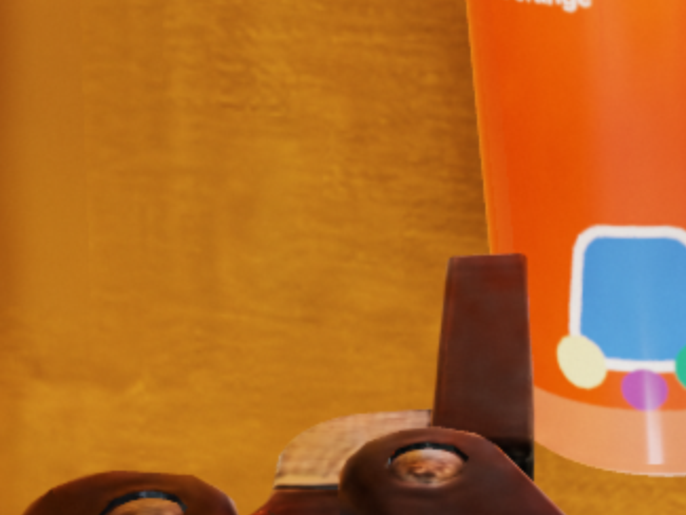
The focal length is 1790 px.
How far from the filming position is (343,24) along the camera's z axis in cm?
26.5

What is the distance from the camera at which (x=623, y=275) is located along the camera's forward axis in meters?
0.22

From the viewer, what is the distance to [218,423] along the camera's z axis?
0.975ft

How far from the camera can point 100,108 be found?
0.914ft

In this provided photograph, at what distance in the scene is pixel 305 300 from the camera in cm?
28.5

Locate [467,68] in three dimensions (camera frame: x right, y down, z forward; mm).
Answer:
(18, -28, 264)

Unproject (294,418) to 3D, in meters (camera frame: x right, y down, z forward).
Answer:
(-0.008, 0.026, 0.294)

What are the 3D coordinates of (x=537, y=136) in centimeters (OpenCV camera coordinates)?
(2.4, -1.5, 22.0)

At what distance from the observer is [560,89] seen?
0.703 ft

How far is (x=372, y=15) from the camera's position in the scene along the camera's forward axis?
263 mm

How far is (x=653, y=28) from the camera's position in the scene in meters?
0.21

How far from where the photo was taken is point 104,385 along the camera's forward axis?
0.30 metres
